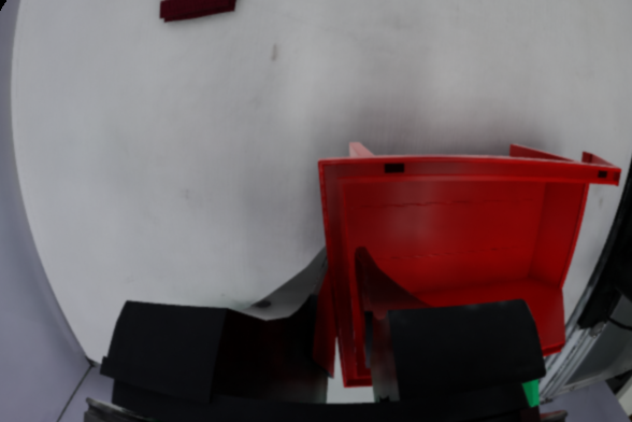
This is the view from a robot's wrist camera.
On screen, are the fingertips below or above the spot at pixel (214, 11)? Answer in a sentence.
The fingertips appear below the spot at pixel (214, 11) in the frame.
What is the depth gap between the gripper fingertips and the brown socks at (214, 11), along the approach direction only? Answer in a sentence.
Measured along the approach axis, the fingertips are short of the brown socks at (214, 11) by 5.0 inches.
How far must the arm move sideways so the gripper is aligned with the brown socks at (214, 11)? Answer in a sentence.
The off-center distance of the brown socks at (214, 11) from the gripper centerline is 3.4 inches left.
